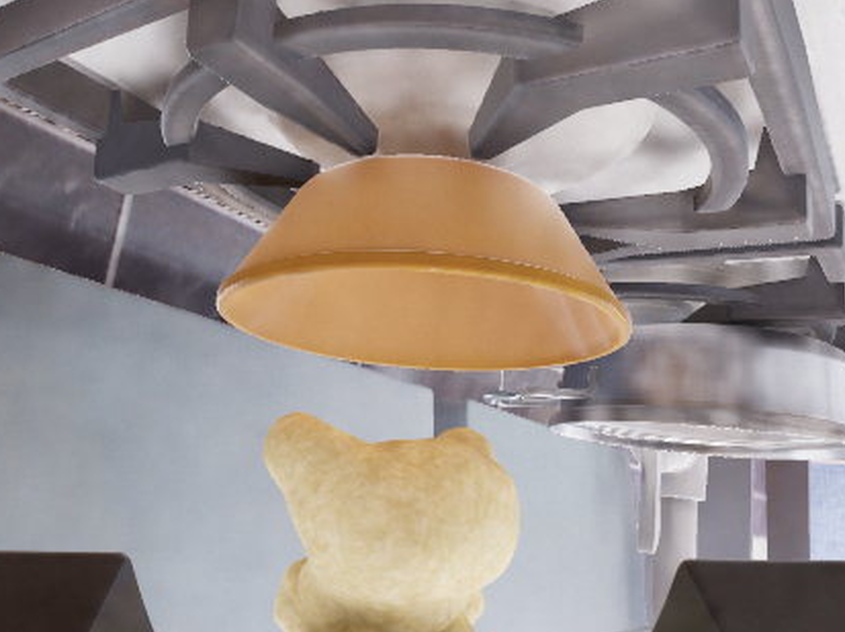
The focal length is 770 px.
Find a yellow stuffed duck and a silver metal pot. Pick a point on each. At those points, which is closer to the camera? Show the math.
Yellow stuffed duck: pixel (352, 498), depth: about 12.8 cm
Silver metal pot: pixel (651, 387), depth: about 21.7 cm
Compare the depths: 12.8 < 21.7
Answer: yellow stuffed duck
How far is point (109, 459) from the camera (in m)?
0.190
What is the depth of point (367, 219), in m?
0.123
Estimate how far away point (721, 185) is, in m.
0.141
